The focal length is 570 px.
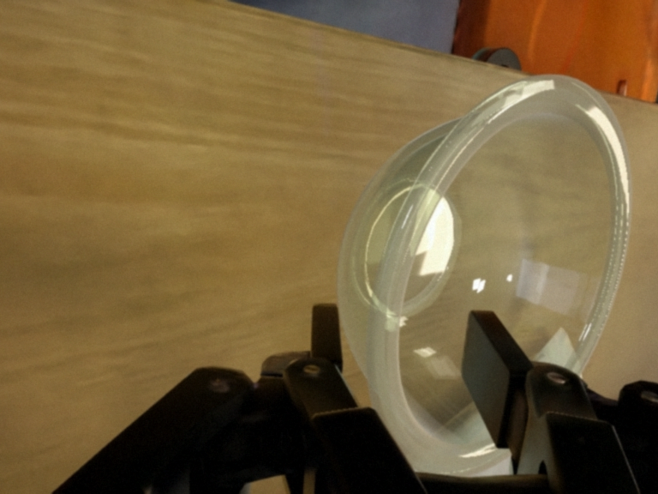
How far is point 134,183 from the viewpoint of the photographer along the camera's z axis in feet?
0.68

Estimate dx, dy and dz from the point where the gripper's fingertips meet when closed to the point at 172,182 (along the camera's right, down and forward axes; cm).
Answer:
(-8.0, -5.1, 4.6)

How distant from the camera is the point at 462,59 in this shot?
11.64 inches

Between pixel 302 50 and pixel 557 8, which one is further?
pixel 557 8

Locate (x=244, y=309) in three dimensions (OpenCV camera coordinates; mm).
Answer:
(-37, 27, 252)

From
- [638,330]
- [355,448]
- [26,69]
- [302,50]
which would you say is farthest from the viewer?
[638,330]

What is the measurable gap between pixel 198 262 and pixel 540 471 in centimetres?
16.2

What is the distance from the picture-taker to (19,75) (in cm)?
17.8

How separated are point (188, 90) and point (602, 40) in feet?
1.97

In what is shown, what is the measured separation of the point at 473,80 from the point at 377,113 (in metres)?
0.07

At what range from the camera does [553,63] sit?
60.5cm

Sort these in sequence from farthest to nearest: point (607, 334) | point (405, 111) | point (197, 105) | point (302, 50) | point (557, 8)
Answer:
1. point (557, 8)
2. point (607, 334)
3. point (405, 111)
4. point (302, 50)
5. point (197, 105)

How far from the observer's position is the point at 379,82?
0.27 meters

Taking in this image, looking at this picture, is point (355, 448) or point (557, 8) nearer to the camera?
point (355, 448)

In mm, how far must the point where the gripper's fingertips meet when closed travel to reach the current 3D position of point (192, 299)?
100

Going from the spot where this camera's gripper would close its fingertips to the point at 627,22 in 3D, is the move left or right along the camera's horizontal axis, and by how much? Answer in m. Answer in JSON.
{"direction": "right", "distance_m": 0.333}

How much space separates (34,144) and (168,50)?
0.06 meters

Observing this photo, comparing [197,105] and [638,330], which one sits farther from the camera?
[638,330]

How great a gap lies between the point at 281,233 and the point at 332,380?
14.2 cm

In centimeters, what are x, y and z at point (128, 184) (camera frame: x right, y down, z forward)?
(-7.2, -2.2, 20.7)

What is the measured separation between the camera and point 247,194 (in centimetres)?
23.8

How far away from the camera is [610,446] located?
0.10m

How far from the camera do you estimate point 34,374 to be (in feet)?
0.67

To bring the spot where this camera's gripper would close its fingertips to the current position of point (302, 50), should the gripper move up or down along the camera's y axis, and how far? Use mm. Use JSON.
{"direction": "up", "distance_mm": 107}

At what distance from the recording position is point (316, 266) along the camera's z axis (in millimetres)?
271

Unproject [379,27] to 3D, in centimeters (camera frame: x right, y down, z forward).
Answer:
(5.5, -24.2, 63.5)

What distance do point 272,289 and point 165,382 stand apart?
0.194ft
